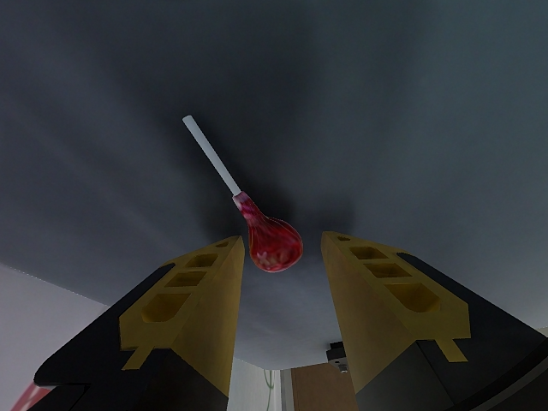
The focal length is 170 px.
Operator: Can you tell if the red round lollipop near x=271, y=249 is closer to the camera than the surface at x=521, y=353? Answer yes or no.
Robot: No
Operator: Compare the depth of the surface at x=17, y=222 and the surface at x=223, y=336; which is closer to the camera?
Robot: The surface at x=223, y=336
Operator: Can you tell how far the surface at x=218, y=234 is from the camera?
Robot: 10.1 cm
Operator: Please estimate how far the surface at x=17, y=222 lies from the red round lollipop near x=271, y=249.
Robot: 13.6 cm
